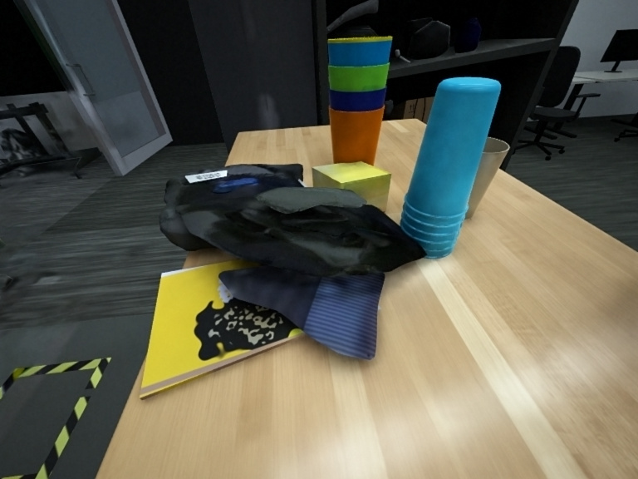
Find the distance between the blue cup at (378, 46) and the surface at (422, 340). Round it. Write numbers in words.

thirty-six centimetres

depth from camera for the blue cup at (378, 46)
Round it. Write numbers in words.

thirty-three centimetres

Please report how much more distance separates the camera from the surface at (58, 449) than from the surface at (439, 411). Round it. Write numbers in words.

eighty-two centimetres

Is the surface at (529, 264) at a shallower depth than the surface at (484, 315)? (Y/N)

N

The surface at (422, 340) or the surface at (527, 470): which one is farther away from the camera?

the surface at (422, 340)

